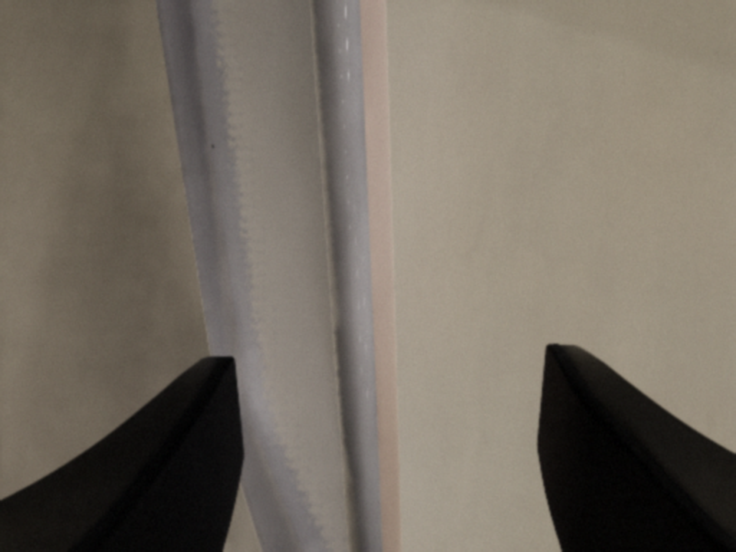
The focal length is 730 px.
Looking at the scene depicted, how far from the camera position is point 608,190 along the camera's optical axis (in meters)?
0.39

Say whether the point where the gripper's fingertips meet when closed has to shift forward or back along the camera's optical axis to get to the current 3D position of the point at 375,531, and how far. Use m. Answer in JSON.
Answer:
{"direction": "back", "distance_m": 0.023}

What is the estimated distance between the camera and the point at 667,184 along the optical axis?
39.3cm

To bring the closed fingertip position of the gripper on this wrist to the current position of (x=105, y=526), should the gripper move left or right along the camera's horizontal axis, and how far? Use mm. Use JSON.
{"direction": "left", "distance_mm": 30}

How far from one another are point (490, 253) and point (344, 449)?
10.78 inches

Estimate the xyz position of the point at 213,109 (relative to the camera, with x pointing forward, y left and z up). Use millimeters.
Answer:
(231, 49, 53)

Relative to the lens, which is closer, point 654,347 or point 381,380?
point 381,380

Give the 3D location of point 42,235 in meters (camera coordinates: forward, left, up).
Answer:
(0.322, 0.144, 0.018)

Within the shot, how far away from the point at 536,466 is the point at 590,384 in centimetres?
26.1

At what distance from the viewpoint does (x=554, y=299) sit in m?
0.37

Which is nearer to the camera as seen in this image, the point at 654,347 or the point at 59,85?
the point at 59,85

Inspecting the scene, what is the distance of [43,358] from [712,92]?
0.38 meters

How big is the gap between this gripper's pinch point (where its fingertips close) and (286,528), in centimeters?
14.0

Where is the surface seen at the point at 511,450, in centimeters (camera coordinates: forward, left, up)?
(34.6, -6.8, -8.3)

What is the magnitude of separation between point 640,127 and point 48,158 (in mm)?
303

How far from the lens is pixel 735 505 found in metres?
0.07

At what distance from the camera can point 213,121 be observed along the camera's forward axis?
0.772 ft

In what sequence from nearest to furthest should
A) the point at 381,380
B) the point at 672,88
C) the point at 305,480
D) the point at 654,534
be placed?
the point at 654,534 → the point at 381,380 → the point at 305,480 → the point at 672,88

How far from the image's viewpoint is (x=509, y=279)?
363 mm

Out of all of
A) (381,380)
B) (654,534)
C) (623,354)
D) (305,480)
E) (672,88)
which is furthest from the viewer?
(672,88)

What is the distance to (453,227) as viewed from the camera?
1.190ft

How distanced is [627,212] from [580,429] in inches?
12.20

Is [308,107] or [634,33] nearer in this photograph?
[308,107]

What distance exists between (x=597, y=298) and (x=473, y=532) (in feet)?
0.43

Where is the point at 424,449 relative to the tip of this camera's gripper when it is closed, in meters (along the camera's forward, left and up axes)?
(0.212, -0.023, -0.059)

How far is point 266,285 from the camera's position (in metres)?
0.20

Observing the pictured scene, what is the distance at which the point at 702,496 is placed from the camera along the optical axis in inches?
2.91
